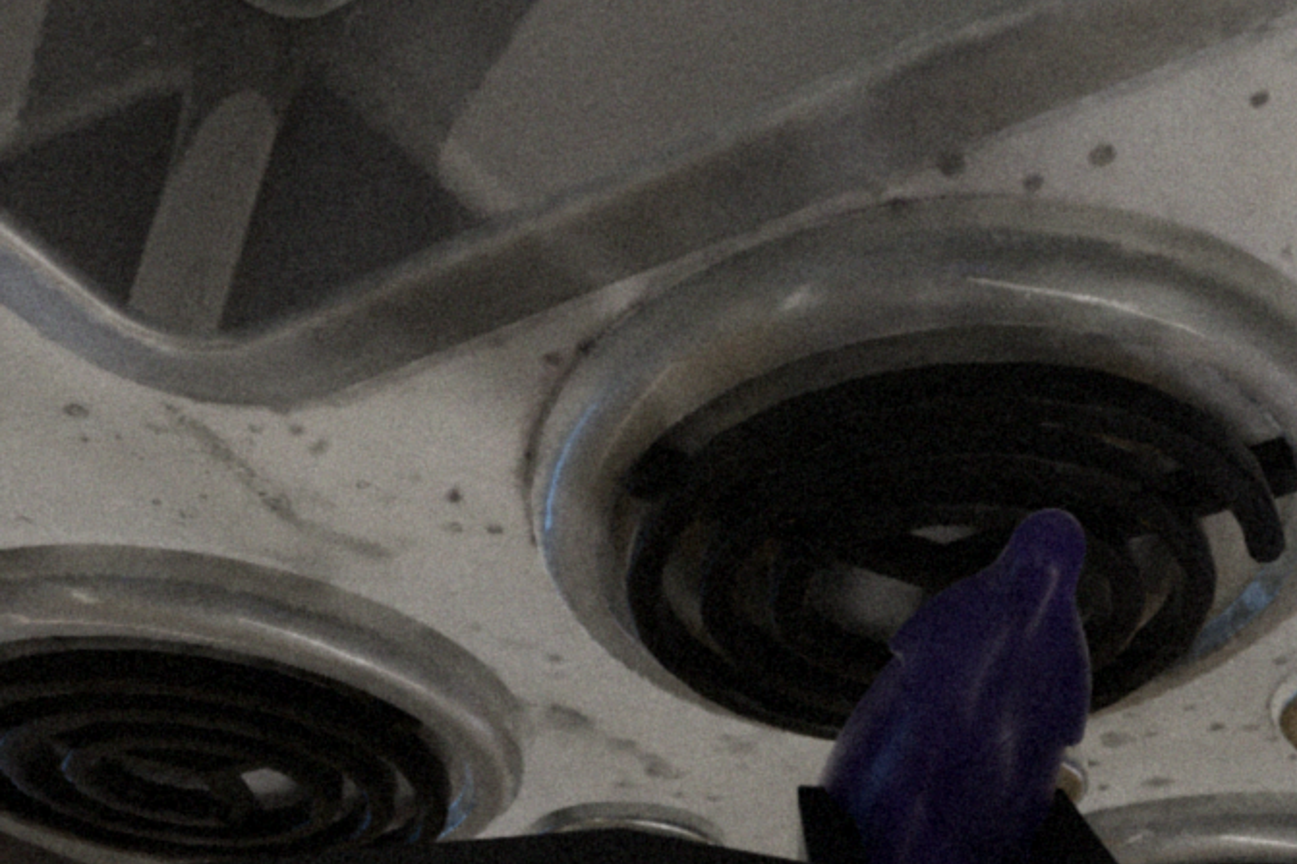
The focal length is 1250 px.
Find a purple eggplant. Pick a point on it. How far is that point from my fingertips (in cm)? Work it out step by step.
Where the fingertips would meet: at (926, 841), depth ~ 16.5 cm
Purple eggplant: at (942, 801), depth ~ 14.1 cm
Ahead = object depth - fingertip depth = 14.1 - 16.5 = -2.4 cm
Right of the fingertips ~ -0.2 cm
Down from the fingertips ~ -1.0 cm
Total distance = sqrt(ahead**2 + right**2 + down**2) = sqrt((-2.4)**2 + (-0.2)**2 + (-1.0)**2) = 2.6 cm
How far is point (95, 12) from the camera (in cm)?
17.7
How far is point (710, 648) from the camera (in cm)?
23.4
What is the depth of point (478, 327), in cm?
17.4
